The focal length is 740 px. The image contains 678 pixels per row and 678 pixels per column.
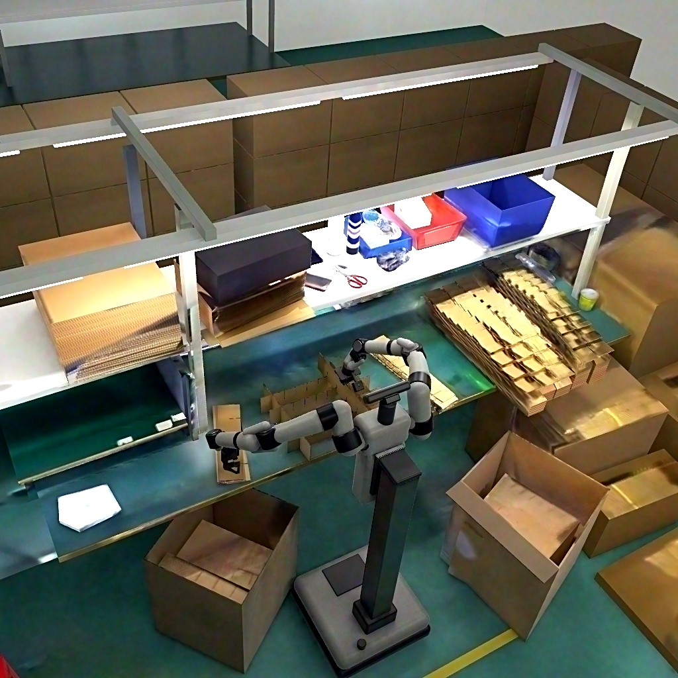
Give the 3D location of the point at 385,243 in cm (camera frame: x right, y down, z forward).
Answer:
(21.6, -44.9, 349.2)

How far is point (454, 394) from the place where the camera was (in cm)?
345.0

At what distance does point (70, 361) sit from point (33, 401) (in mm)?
645

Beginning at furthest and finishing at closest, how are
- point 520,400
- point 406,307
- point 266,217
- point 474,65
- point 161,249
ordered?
1. point 406,307
2. point 474,65
3. point 520,400
4. point 266,217
5. point 161,249

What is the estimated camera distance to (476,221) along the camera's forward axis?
3576mm

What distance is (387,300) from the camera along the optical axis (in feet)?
13.229

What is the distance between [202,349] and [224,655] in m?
1.395

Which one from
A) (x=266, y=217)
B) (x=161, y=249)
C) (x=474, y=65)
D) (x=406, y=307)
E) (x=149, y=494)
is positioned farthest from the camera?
(x=406, y=307)

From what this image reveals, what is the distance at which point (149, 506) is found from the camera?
2.922m

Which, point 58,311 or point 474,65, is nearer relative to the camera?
point 58,311

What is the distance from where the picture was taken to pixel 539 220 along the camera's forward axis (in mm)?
3574

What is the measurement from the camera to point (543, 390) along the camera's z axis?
3513mm

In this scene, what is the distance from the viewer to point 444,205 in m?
3.642

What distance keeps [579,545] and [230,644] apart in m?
1.627

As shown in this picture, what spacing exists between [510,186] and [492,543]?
1.748 m

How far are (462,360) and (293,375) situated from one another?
0.848 metres

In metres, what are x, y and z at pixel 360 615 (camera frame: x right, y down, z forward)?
(0.093, 1.200, 3.230)

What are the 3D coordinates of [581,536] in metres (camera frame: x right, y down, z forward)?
(1.077, 0.877, 3.302)

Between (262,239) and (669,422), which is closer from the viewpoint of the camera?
(262,239)

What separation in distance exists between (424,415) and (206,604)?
1218 millimetres

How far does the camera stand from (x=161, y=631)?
339.0 centimetres

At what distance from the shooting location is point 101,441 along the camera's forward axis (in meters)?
3.002

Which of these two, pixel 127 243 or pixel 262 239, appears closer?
pixel 127 243
